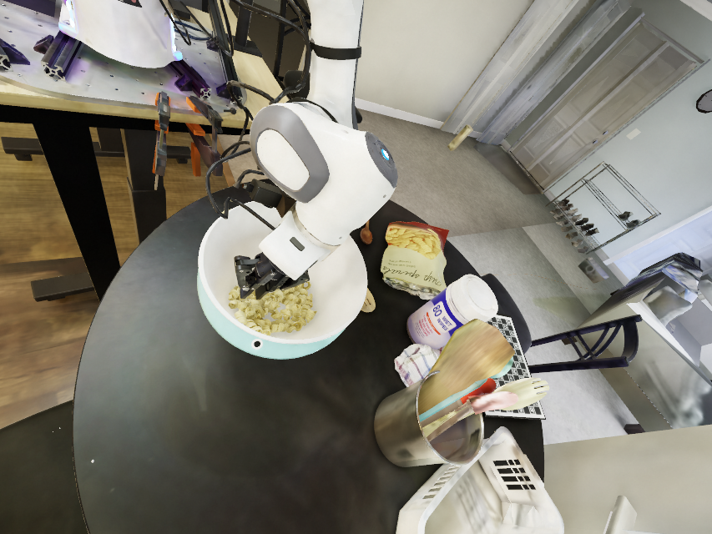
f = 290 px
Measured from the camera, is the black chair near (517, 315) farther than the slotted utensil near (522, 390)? Yes.
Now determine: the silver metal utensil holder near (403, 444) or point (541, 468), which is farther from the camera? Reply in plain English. Comparing the silver metal utensil holder near (403, 444) with point (541, 468), the object at greater depth is point (541, 468).
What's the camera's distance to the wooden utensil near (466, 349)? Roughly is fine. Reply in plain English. The distance from the camera to the wooden utensil near (466, 349) is 49 cm.
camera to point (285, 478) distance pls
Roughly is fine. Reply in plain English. From the viewpoint of this photo, point (285, 478) is 47 cm away.
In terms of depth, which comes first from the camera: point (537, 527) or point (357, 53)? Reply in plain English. In this photo, of point (537, 527) and point (357, 53), the one closer to the camera is point (357, 53).
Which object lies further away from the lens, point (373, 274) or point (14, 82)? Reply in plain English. From the camera's viewpoint, the farther of point (373, 274) and point (14, 82) is point (373, 274).
